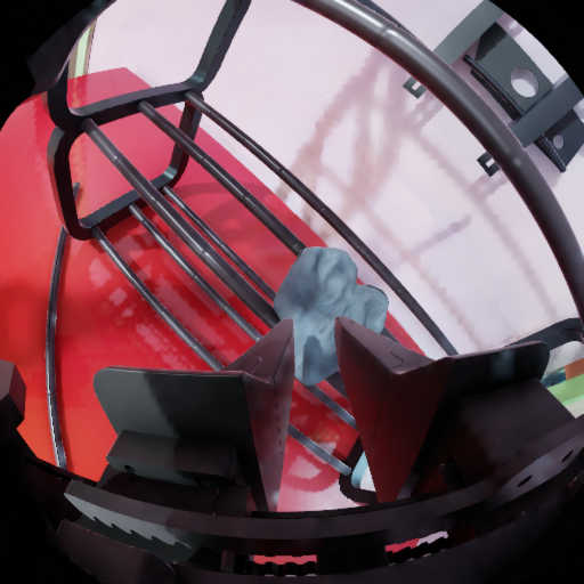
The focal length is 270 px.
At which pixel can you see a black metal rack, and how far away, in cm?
(205, 72), 21.7 cm

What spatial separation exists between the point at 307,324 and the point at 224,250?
22.3cm

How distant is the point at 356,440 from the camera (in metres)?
0.327

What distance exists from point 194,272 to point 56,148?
20.0 cm

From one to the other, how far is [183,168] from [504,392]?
15.83 inches

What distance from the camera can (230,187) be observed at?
190 mm

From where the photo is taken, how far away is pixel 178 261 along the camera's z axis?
0.300 metres

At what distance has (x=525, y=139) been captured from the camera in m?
0.205

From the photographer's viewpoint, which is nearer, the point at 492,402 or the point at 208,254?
the point at 492,402

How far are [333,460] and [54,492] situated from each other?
0.309 meters

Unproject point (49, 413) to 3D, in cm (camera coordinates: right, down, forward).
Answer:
(-23.4, 11.7, 17.3)

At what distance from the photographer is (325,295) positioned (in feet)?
0.534

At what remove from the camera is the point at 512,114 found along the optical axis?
213 mm

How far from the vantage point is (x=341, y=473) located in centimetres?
28.9

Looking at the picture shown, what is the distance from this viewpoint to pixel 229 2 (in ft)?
0.504

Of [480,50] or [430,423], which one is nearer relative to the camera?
[430,423]

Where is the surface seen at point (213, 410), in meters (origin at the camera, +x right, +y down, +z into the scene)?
(-0.012, 0.018, 0.039)

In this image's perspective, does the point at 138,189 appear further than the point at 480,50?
No

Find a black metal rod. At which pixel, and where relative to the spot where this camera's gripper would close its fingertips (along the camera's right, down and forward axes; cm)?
(49, 374), offset (-24.9, 6.6, 7.6)
